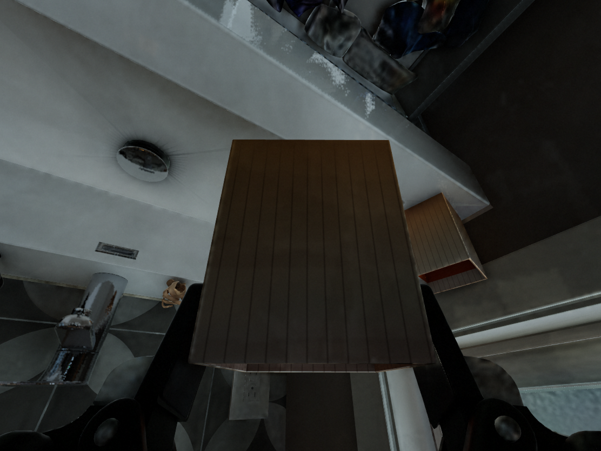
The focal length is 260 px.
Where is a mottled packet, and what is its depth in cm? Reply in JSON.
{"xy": [329, 22], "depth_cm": 32.9}
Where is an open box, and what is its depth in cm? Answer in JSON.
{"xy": [357, 292], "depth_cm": 8.0}
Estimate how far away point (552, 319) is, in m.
0.25
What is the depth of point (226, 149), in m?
0.38
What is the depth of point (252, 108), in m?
0.20
